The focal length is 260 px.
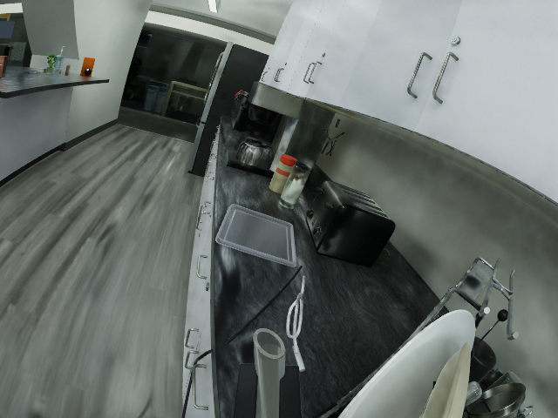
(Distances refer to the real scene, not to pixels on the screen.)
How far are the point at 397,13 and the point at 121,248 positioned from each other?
6.660ft

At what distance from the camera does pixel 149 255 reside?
5.623ft

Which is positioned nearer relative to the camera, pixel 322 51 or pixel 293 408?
pixel 293 408

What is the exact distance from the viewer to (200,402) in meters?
0.475

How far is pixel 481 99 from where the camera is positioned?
1.048 feet

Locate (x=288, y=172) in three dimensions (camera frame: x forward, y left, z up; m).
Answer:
(1.169, -0.041, 0.163)

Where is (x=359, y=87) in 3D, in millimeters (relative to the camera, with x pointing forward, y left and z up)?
(716, -247, 372)

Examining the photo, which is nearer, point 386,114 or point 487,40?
point 487,40

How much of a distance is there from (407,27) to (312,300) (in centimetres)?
76.8

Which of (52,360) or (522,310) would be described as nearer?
(522,310)

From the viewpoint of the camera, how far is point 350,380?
426mm

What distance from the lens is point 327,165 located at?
1516mm

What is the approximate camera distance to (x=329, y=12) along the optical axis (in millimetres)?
1138

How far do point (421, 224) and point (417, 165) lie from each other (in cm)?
22.3

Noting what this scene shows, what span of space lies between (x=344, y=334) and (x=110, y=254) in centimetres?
165.6

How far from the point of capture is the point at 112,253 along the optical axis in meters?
1.553

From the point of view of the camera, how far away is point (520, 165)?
0.248 m

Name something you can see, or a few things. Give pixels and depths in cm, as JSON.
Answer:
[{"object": "toaster", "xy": [360, 238], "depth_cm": 81.8}, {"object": "cream plate", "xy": [447, 387], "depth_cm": 12.9}, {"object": "glass jar", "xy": [302, 168], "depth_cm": 102.2}, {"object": "clear plastic lid", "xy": [234, 232], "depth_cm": 76.6}, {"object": "dish rack", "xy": [335, 409], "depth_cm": 20.7}, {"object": "wall cupboard door", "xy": [377, 88], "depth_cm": 62.8}]
